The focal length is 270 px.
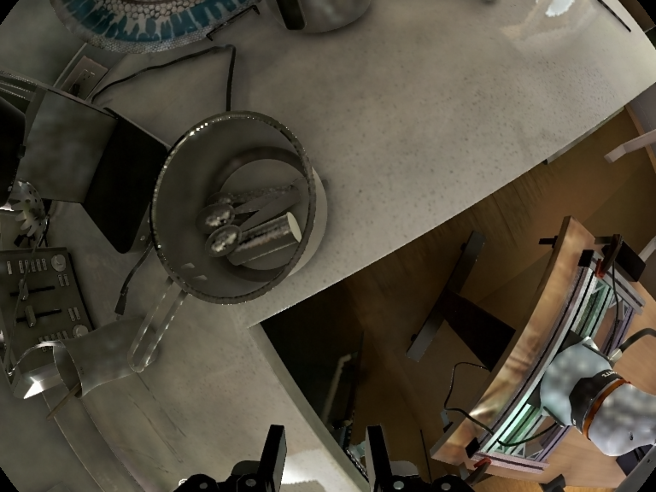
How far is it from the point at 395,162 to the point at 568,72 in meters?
0.350

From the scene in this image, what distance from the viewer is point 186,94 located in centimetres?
34.1

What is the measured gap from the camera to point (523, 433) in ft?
1.246

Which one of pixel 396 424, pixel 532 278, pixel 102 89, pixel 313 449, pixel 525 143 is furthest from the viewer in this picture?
pixel 532 278

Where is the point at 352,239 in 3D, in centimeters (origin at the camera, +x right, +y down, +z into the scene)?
(2.7, -0.7, 30.4)

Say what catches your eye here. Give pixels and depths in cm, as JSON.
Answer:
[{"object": "steel cylinder", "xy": [285, 229], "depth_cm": 27.4}, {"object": "black power cord", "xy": [229, 96], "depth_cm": 29.8}, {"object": "steel pasta spoon", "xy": [26, 208], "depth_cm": 22.0}]

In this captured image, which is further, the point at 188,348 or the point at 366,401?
the point at 366,401

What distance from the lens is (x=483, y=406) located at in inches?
17.03

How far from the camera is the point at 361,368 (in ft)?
2.365

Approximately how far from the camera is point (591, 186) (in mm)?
986

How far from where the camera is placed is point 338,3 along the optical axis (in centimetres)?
24.7

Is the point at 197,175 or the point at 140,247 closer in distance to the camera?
the point at 197,175

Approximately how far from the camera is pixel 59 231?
0.410 m

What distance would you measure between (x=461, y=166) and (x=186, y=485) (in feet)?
1.158

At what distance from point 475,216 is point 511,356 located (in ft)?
2.758

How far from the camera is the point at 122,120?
323mm

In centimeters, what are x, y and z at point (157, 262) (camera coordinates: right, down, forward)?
(-25.4, 2.5, 35.1)

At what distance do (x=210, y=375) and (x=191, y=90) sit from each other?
433 mm
